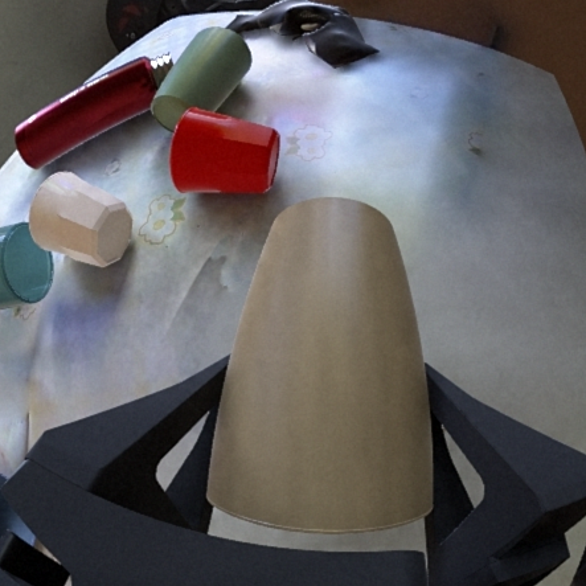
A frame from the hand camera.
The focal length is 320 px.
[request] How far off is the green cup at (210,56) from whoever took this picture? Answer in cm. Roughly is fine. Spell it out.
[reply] twenty-three centimetres
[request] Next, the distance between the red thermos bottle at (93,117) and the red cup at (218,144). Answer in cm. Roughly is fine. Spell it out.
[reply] nineteen centimetres
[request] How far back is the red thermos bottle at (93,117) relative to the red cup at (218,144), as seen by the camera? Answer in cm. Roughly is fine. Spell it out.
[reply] seven centimetres
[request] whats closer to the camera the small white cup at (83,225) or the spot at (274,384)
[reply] the spot at (274,384)
